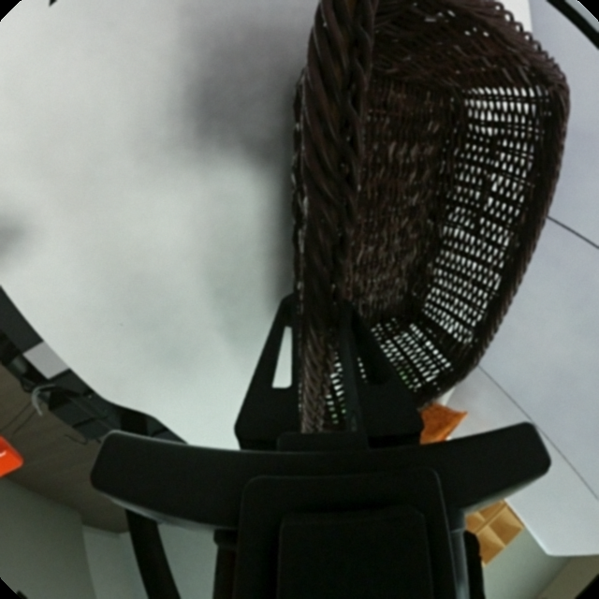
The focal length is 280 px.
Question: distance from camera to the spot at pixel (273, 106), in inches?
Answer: 5.5 in

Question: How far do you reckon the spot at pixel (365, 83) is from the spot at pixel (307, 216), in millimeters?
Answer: 44 mm

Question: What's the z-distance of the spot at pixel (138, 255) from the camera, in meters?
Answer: 0.156 m

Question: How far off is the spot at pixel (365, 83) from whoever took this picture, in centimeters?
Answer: 6.0 cm

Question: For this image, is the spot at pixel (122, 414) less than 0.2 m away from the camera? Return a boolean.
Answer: False

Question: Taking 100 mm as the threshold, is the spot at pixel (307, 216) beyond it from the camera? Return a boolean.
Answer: False

